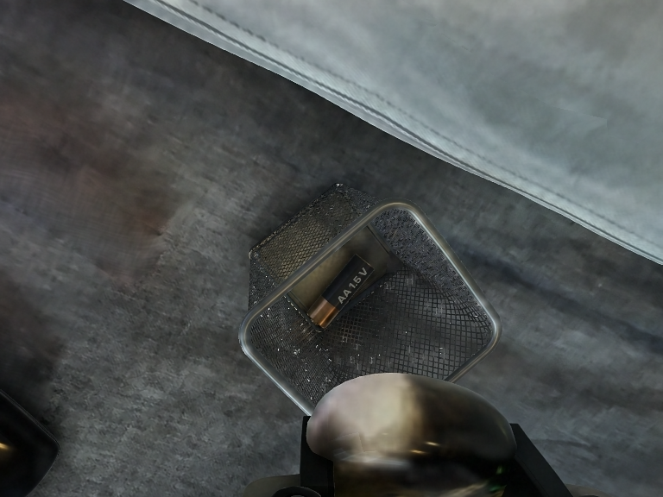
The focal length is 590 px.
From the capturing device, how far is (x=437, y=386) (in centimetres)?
13.8

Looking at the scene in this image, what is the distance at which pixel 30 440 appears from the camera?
324 mm

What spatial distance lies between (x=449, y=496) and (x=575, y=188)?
0.405ft

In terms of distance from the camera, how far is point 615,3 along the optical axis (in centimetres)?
16.3

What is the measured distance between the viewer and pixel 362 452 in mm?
128

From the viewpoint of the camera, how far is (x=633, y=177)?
0.20 metres

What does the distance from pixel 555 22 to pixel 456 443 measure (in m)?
0.12

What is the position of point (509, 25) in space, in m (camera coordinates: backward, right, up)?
(-0.171, 0.051, 0.064)

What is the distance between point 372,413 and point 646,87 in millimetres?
127

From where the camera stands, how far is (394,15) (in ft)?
0.57

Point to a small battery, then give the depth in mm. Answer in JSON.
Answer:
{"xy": [340, 293], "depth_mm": 354}

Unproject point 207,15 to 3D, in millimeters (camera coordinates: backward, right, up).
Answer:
(-199, -42, 78)

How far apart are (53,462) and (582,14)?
13.39 inches

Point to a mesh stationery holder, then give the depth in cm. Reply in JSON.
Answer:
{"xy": [325, 254], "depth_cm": 25.0}

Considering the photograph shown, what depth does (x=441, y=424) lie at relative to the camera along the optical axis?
0.425 feet

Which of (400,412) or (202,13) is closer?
(400,412)

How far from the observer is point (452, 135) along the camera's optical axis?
21.0 cm

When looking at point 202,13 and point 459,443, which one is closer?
point 459,443
